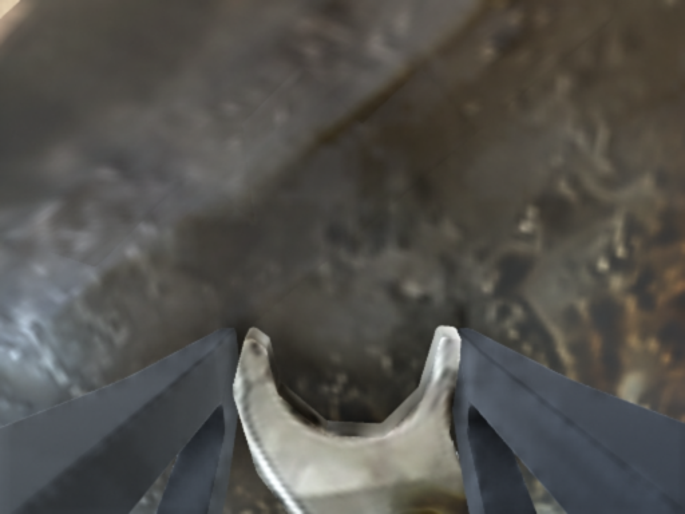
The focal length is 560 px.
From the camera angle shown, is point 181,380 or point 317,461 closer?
point 181,380

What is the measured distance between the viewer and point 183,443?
7.2 centimetres

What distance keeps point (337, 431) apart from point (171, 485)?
0.031 metres

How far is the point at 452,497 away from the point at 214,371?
0.173ft

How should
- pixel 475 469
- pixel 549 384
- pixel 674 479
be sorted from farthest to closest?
pixel 475 469 → pixel 549 384 → pixel 674 479

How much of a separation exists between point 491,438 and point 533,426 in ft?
0.094

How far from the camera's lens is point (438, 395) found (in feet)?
0.329

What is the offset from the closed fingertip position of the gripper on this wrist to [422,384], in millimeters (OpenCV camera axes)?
(14, 4, -3)

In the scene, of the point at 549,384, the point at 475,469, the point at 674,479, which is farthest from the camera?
the point at 475,469

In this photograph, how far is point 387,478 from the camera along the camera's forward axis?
10.5 cm

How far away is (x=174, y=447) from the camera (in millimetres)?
69

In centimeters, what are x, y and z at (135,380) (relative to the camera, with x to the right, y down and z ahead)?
(-2.5, 1.5, 6.9)

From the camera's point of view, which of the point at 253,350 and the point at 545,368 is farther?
the point at 253,350

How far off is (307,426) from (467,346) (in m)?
0.033

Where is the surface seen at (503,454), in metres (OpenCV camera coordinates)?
(0.026, 0.031, 0.089)

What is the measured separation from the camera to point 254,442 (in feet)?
0.337

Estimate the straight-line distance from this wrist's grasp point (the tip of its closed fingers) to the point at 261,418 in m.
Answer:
0.019

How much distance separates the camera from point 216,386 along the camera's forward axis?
87 mm

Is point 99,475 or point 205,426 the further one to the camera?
point 205,426

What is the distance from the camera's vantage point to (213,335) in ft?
0.312

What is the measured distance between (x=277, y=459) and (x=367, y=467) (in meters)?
0.017

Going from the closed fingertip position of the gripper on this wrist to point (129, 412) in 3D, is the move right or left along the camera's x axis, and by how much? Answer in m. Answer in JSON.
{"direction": "left", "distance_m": 0.022}

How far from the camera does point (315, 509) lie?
106 mm

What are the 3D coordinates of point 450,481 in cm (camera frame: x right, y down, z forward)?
(2.0, 4.2, 10.5)

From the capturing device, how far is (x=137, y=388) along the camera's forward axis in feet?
0.215

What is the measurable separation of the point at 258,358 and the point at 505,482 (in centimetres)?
4.5
